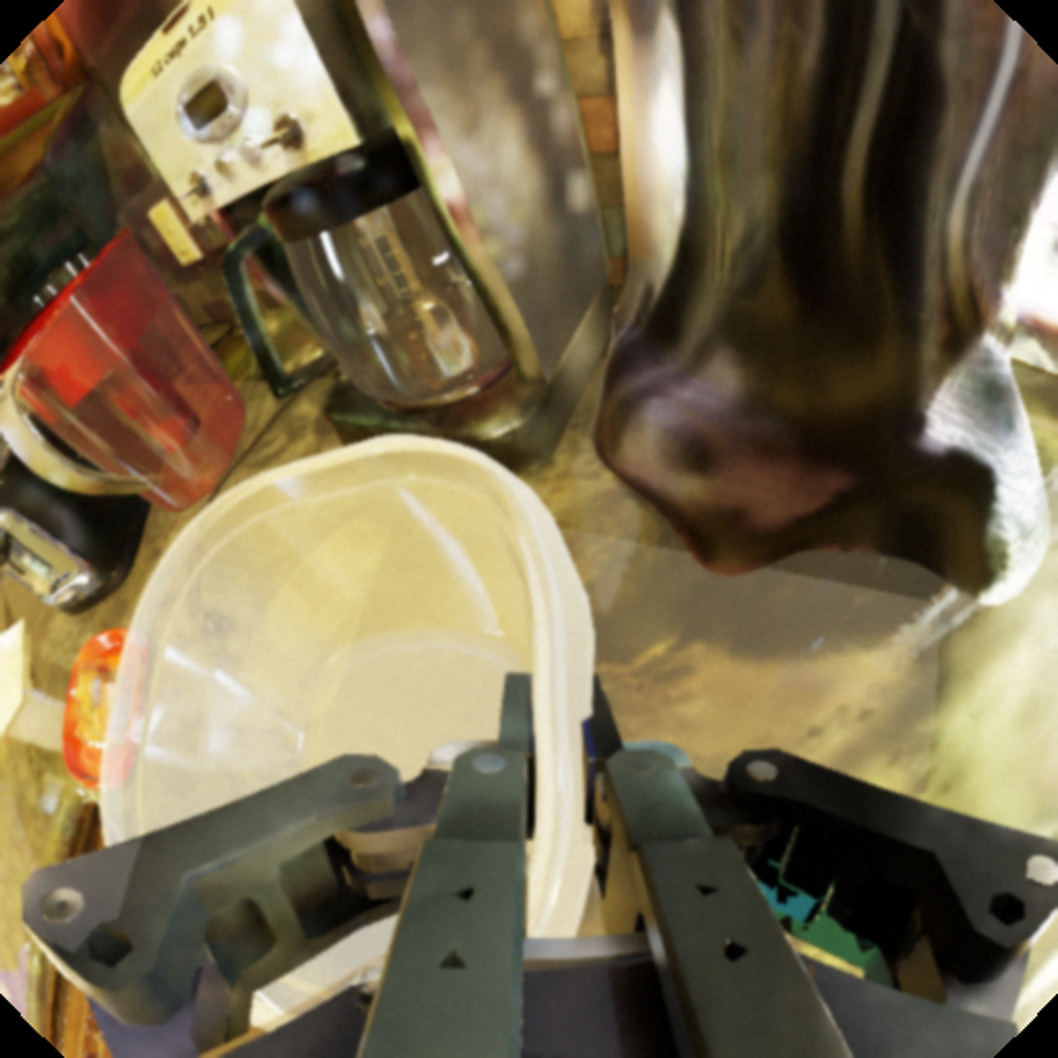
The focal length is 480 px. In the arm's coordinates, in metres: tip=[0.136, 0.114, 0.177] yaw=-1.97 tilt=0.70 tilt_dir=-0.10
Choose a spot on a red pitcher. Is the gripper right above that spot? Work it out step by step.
Red pitcher: pixel (83, 364)
Spot straight below the gripper: (604, 753)
Error right in the image ≈ -0.350 m
Error up in the image ≈ 0.222 m
Image right, in the arm's axes = (cos(yaw), sin(yaw)) = (cos(-1.97), sin(-1.97)) = (-0.389, -0.921)
Image up, in the arm's axes = (-sin(yaw), cos(yaw)) = (0.921, -0.389)
Move = error right × image right + error up × image up = -0.350 × (-0.389, -0.921) + 0.222 × (0.921, -0.389) = (0.341, 0.236) m
Target = tip + move = (0.136, 0.114) + (0.341, 0.236) = (0.477, 0.350) m
Length of the move = √(0.341² + 0.236²) = 0.415 m
Lined up (within 0.02 m)? 0.415 ≥ 0.02, so no
